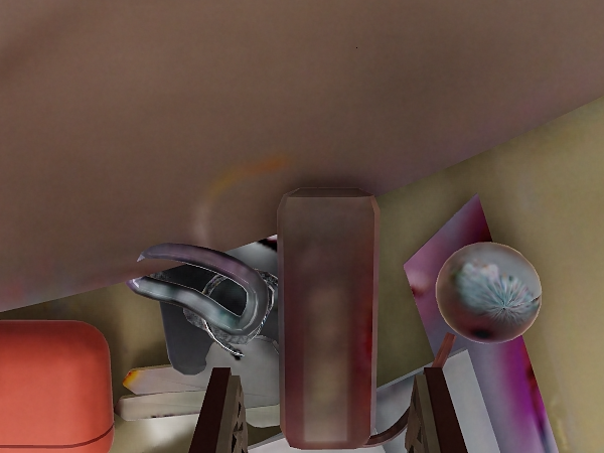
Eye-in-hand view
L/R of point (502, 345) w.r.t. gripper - Right
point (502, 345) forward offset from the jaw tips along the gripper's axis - 3.7 cm
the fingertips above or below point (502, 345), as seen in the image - Below
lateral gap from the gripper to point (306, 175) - 0.5 cm to the left
